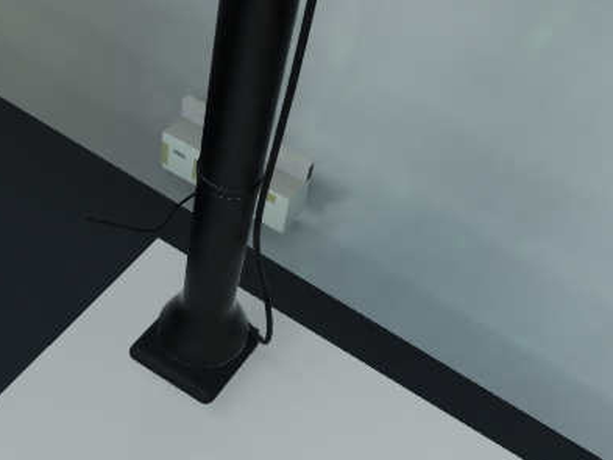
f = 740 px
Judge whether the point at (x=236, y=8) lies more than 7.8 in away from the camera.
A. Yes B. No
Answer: A.
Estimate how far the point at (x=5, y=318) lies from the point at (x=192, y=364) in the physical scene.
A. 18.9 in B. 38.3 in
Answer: B.
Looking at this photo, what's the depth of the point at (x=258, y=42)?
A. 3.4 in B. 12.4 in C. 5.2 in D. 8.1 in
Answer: B.
